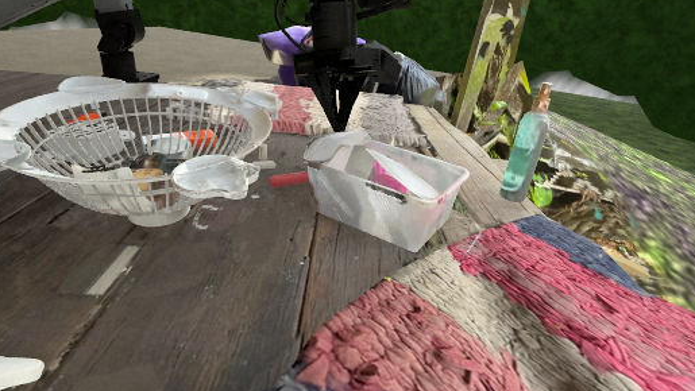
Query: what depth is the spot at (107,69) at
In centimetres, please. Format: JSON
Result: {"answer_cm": 79.2}
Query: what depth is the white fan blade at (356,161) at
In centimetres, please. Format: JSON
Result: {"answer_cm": 40.7}
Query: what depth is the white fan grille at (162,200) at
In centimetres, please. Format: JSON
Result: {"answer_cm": 35.9}
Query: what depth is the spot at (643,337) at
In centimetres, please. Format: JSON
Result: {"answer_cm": 29.7}
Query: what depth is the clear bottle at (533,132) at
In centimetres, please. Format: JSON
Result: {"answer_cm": 46.2}
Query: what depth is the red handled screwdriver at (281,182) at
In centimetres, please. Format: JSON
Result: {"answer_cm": 48.6}
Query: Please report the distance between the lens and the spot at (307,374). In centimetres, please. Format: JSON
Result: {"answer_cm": 24.4}
